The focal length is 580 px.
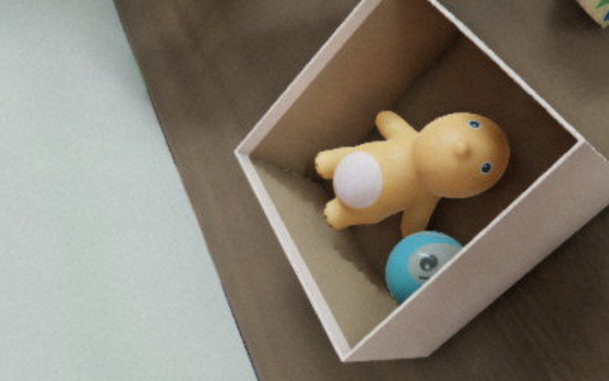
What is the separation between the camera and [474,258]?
31.3cm

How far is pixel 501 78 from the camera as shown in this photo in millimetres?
415

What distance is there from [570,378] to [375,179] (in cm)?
17.3

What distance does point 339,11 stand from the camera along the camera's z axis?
1.792 feet

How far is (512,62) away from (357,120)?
0.425 feet

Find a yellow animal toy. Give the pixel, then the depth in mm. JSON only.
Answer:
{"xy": [374, 170], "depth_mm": 390}

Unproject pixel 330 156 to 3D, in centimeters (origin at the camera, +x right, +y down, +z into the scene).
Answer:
(2.0, -2.6, 42.8)

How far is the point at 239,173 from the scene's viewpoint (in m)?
0.595

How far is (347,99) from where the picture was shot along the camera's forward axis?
1.476ft

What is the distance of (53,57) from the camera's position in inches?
25.94

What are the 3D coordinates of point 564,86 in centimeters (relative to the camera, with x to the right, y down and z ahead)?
(18.0, -7.2, 38.4)

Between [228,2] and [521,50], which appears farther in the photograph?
[228,2]

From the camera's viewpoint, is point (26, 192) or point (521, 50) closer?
point (521, 50)

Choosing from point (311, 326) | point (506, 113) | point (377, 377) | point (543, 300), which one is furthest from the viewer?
point (311, 326)

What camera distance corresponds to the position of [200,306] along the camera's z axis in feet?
1.757

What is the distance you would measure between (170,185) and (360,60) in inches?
11.73

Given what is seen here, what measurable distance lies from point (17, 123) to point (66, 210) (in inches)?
4.12

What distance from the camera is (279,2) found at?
60.9 centimetres
